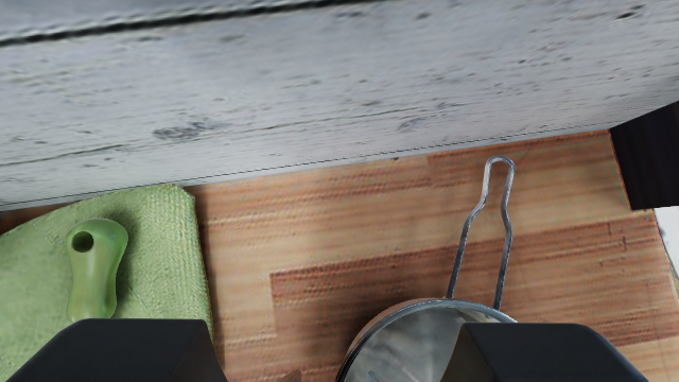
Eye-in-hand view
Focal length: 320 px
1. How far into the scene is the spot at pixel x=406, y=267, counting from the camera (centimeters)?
Approximately 17 cm.
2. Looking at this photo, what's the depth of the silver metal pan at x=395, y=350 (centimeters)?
Roughly 16 cm.
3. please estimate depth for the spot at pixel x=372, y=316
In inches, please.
Depth: 6 in.
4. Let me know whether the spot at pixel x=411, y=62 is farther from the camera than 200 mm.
nope
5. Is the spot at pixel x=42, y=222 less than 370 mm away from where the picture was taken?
yep
